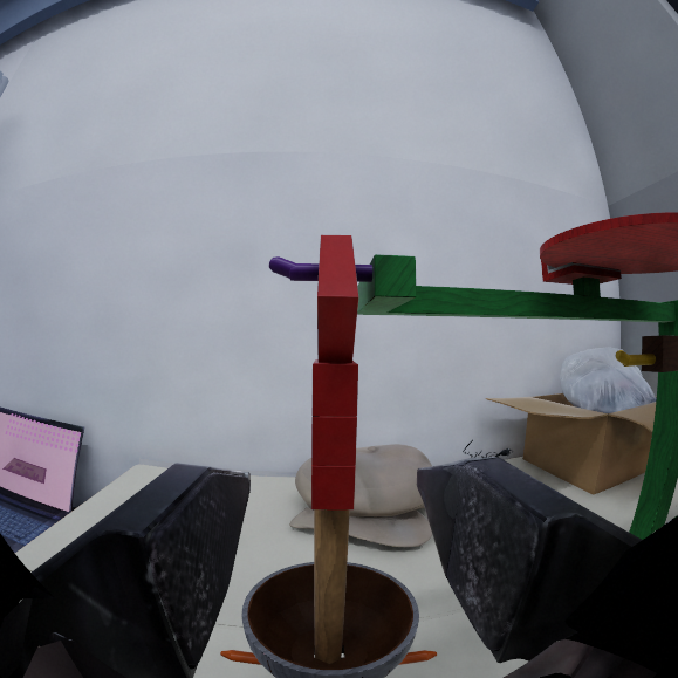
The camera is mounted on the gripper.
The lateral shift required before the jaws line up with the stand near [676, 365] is 0.195 m to the right.
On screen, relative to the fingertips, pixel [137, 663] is lower.
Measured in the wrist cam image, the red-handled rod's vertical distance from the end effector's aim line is 0.003 m up.
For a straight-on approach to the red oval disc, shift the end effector 0.154 m to the right and 0.078 m up.
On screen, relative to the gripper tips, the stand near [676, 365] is higher.
